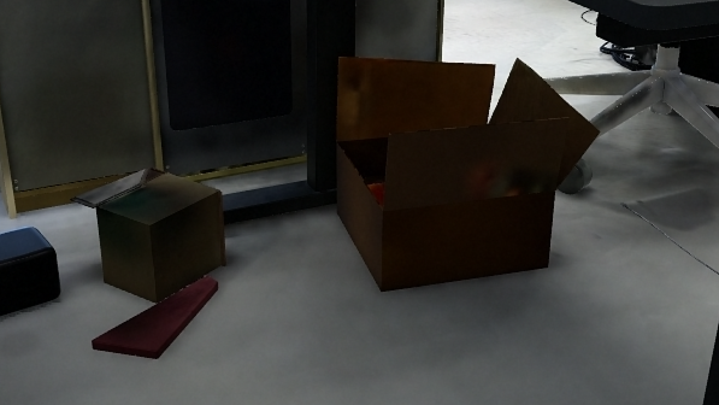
Say the depth of the carton at <460, 180>.
=> Maybe 5.1 feet.
The spot at <367, 98> — depth?
=> It's 5.8 feet away.
Which is further off, the fridge door at <78, 128> or the dark box at <0, 282>?
=> The fridge door lies farther out.
Which is closest to the camera between the spot at <578, 135> and the chair at <636, 89>?
=> The spot at <578, 135> sits closer.
How far into the scene is the spot at <0, 368>, counting from the camera?
=> The spot at <0, 368> sits about 4.7 feet away.
